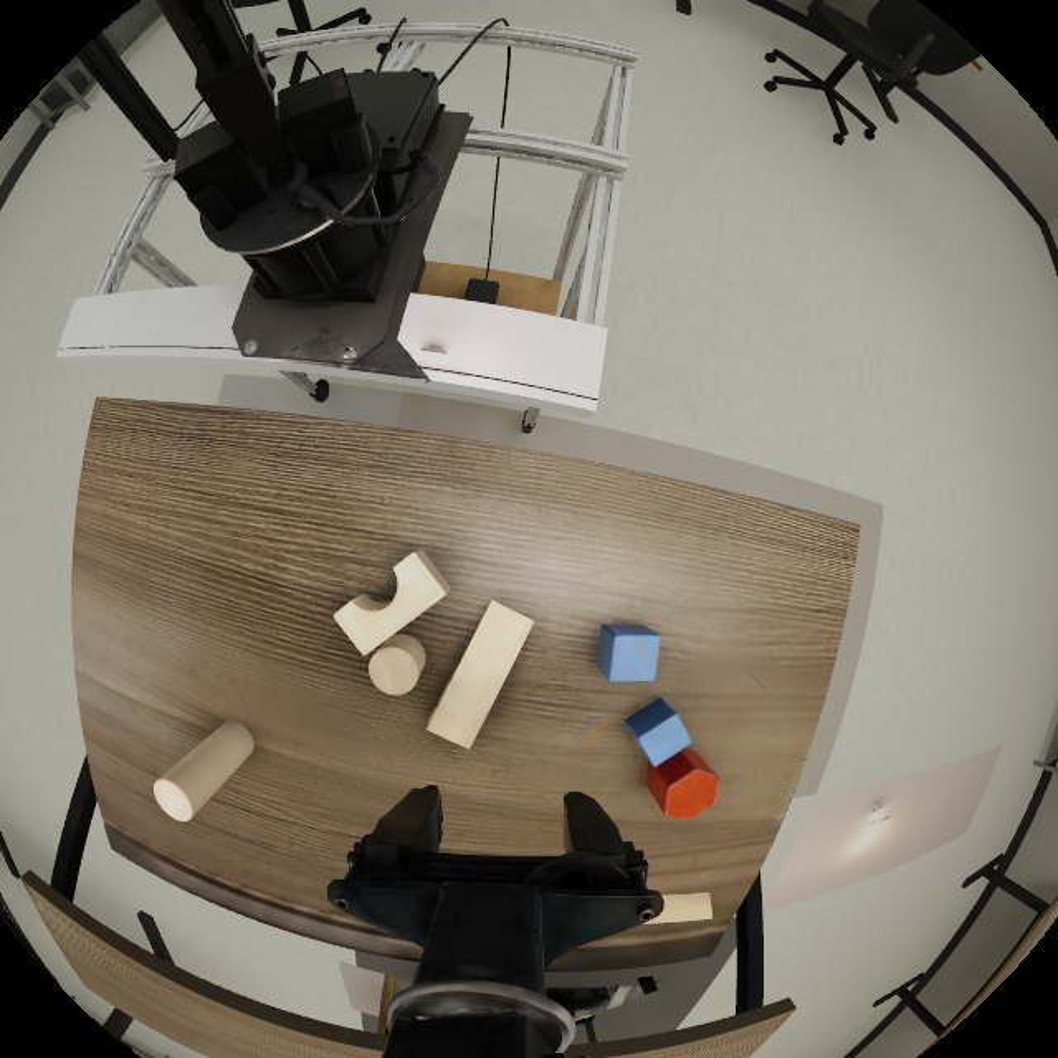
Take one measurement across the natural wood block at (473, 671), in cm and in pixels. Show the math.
Actual span: about 3.0 cm
Edges: (457, 663), (502, 685)
Span in pixels = sqrt((502 - 457)^2 + (685 - 663)^2) = 50 px
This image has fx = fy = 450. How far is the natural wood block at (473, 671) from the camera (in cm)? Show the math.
Distance = focal length * actual span / span in pixels = 450 * 3.0 / 50 = 27.0 cm
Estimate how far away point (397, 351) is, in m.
0.264
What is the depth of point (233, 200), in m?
0.150
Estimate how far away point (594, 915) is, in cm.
9.8
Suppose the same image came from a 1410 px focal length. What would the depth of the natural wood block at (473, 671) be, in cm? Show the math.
Distance = focal length * actual span / span in pixels = 1410 * 3.0 / 50 = 84.6 cm
